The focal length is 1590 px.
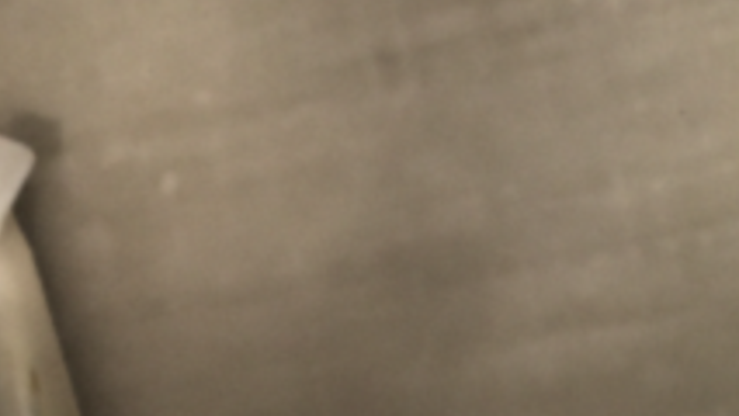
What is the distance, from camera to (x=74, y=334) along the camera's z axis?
16.4 cm

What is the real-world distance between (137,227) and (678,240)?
0.056m

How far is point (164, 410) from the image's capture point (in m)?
0.164

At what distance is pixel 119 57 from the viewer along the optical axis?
166 millimetres

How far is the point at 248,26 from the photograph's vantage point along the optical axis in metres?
0.166

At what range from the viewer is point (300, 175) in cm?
16.5

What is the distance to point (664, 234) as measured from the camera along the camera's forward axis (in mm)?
165

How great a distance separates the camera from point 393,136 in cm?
16.5

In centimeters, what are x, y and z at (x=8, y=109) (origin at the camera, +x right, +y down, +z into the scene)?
(-3.7, -1.0, 16.5)

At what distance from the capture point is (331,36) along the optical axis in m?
0.166

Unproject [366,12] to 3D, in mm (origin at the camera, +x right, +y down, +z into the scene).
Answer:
(0, -20, 166)

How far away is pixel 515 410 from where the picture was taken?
0.164 meters

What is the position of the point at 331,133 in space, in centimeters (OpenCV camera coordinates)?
(-0.4, -0.8, 16.5)
